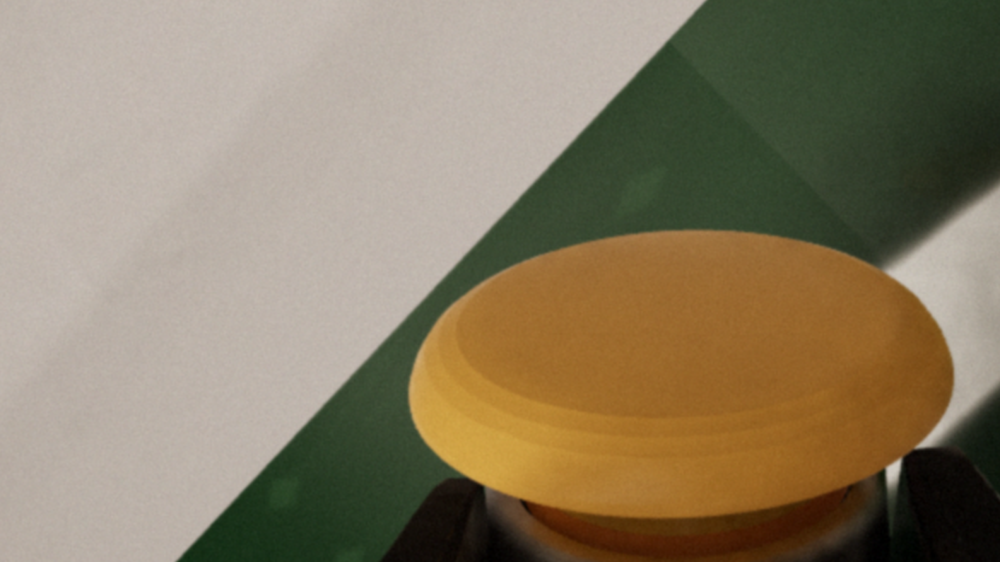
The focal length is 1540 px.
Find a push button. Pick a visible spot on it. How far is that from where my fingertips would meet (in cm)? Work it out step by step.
Where the fingertips would meet: pixel (692, 544), depth: about 12.2 cm
Push button: pixel (700, 415), depth: about 9.3 cm
Ahead = object depth - fingertip depth = 9.3 - 12.2 = -2.9 cm
Right of the fingertips: about 0.0 cm
Down from the fingertips: about -1.6 cm
Distance = sqrt(ahead^2 + right^2 + down^2) = sqrt((-2.9)^2 + 0.0^2 + (-1.6)^2) = 3.3 cm
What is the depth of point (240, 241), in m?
0.318
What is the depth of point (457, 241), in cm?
30.2
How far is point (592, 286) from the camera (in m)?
0.111
